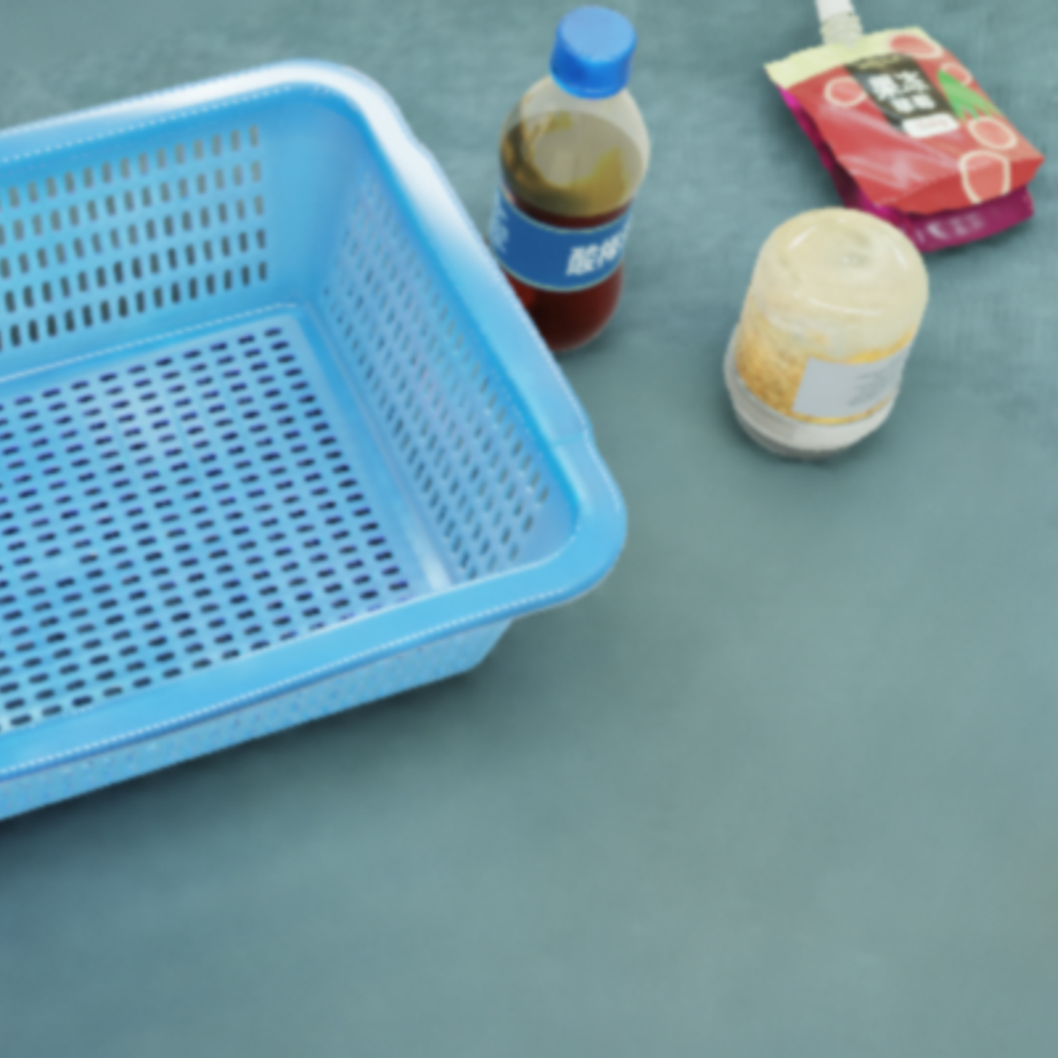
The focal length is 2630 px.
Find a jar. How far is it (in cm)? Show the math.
Location: (839, 305)
Edge pixels: (796, 418), (864, 213)
Apparent size = √((864 - 796)² + (418 - 213)²) = 216 px
Physical size ≈ 8.4 cm
Depth = focal length · physical size / apparent size = 2630 · 8.4 / 216 = 102.3 cm
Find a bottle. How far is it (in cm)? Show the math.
Location: (556, 165)
Edge pixels: (495, 201), (626, 228)
Apparent size = √((626 - 495)² + (228 - 201)²) = 134 px
Physical size ≈ 5.3 cm
Depth = focal length · physical size / apparent size = 2630 · 5.3 / 134 = 104.0 cm
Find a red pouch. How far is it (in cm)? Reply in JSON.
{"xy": [863, 115], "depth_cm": 114.2}
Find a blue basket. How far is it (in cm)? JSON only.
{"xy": [286, 107], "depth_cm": 103.2}
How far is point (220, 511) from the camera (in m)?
1.03
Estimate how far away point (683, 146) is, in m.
1.17
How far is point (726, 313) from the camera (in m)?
1.11
